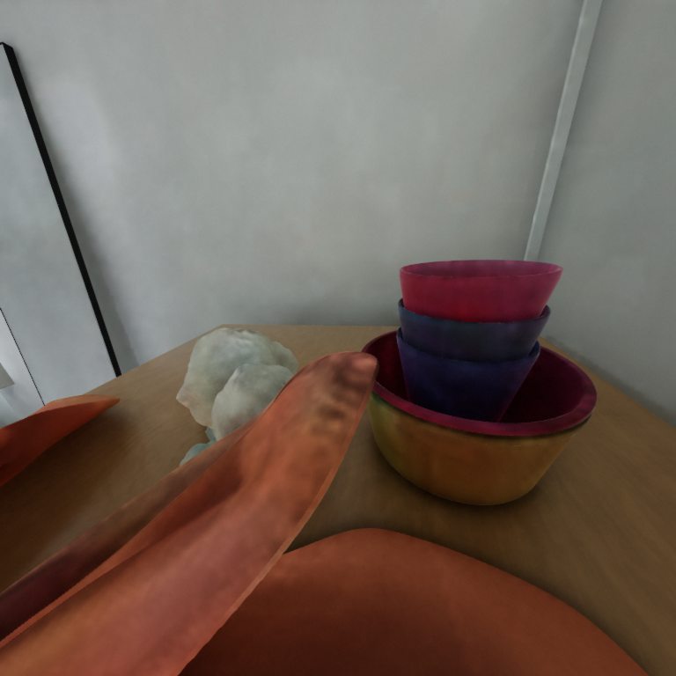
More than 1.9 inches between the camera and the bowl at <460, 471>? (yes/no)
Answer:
Yes
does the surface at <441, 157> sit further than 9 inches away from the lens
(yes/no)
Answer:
Yes
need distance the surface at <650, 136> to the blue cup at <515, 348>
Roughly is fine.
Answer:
10 inches
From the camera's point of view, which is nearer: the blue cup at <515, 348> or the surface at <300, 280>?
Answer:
The blue cup at <515, 348>
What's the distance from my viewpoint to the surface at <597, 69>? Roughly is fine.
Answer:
10 inches
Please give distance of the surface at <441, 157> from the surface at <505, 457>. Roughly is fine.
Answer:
15 inches
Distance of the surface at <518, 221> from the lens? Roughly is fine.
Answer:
14 inches
